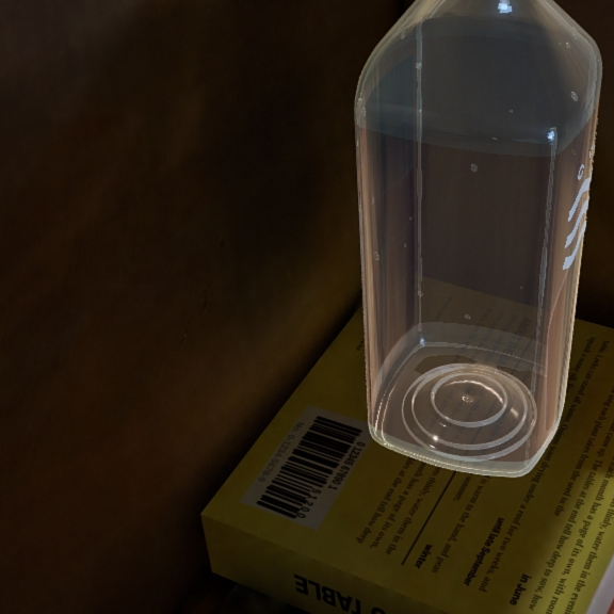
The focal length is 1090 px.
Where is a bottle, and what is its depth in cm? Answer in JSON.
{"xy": [500, 183], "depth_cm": 27.6}
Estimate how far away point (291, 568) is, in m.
0.337
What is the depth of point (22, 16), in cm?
23.8
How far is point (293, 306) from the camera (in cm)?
38.2
